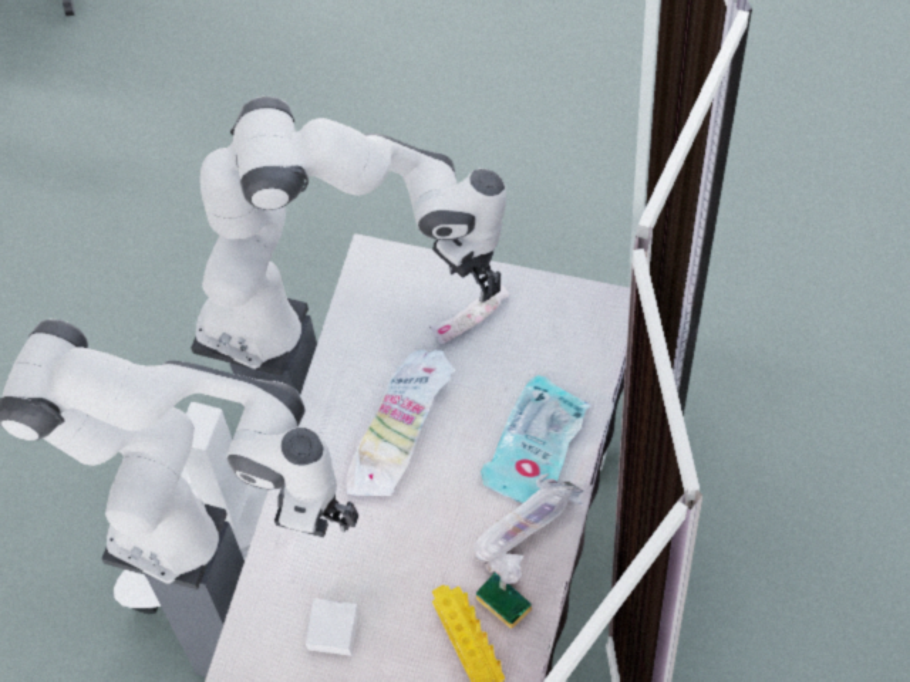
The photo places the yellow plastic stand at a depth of 3.52 m.
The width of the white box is 0.09 m.
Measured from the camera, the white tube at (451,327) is 3.95 m away.
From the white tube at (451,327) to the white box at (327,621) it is 0.70 m.
